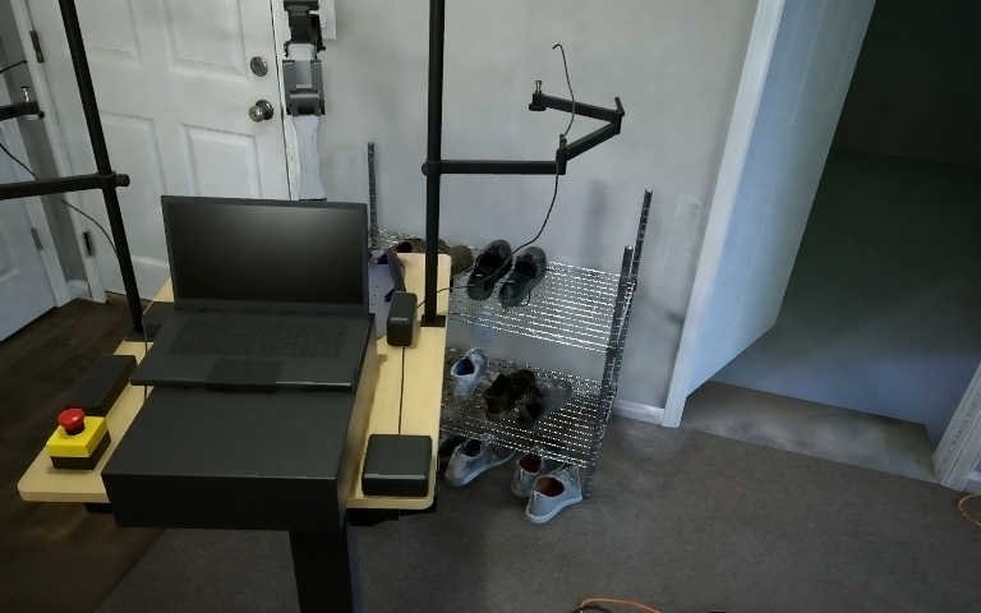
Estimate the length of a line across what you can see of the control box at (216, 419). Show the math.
True size ≈ 36.2 cm
Edges: (134, 417), (364, 423)
Size in pixels = √((364 - 134)² + (423 - 417)²) = 230 px
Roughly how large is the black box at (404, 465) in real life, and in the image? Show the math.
True size ≈ 11.2 cm
Edges: (362, 465), (431, 465)
Size in pixels = 431 - 362 = 69 px
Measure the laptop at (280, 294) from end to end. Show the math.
True size ≈ 37.1 cm
Edges: (172, 291), (368, 298)
Size in pixels = √((368 - 172)² + (298 - 291)²) = 196 px
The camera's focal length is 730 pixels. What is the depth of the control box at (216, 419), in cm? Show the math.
Depth = focal length · true size / size in pixels = 730 · 36.2 / 230 = 114.9 cm
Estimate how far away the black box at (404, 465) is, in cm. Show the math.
Depth = focal length · true size / size in pixels = 730 · 11.2 / 69 = 118.5 cm
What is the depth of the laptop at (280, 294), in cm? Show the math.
Depth = focal length · true size / size in pixels = 730 · 37.1 / 196 = 138.2 cm
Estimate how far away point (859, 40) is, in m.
2.507
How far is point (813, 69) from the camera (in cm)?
231.6
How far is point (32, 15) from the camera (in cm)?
248.4
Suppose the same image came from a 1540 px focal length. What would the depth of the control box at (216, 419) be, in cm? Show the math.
Depth = focal length · true size / size in pixels = 1540 · 36.2 / 230 = 242.4 cm
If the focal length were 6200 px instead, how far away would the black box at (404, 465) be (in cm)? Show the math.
Depth = focal length · true size / size in pixels = 6200 · 11.2 / 69 = 1006.4 cm
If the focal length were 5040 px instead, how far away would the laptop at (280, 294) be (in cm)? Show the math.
Depth = focal length · true size / size in pixels = 5040 · 37.1 / 196 = 954.0 cm
